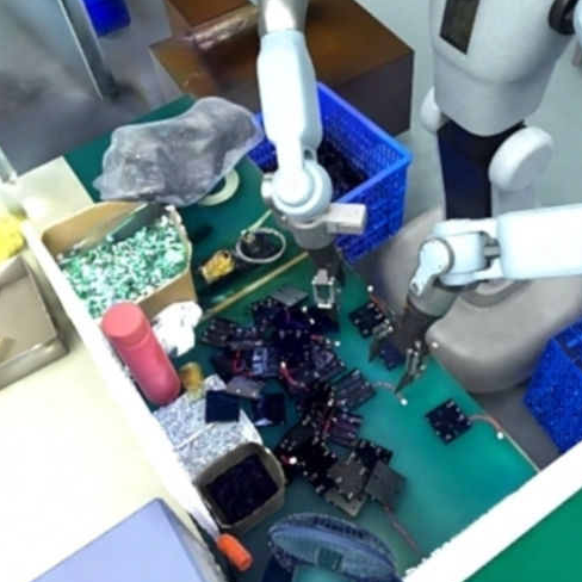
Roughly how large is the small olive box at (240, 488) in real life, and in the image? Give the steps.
Physical span ~ 13.3 cm
Opposite edges: (210, 509), (279, 463)
Span in the image = sqrt((279 - 210)**2 + (509 - 463)**2) = 83 px
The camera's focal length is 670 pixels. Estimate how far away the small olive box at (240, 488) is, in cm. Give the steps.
Distance from the camera = focal length * physical span / span in the image = 670 * 13.3 / 83 = 107.4 cm
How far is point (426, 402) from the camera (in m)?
1.226
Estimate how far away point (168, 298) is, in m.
1.336
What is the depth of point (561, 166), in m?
2.490
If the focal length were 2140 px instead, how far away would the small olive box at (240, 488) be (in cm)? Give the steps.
Distance from the camera = focal length * physical span / span in the image = 2140 * 13.3 / 83 = 342.9 cm
